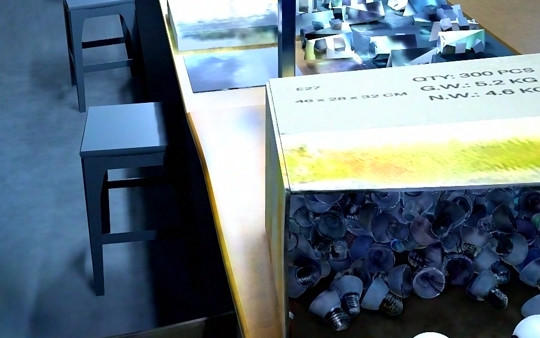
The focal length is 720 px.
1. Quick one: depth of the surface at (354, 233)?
approximately 1.12 meters
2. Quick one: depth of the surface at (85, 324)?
approximately 2.00 meters
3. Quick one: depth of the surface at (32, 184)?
approximately 2.63 meters
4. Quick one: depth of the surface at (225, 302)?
approximately 2.07 meters
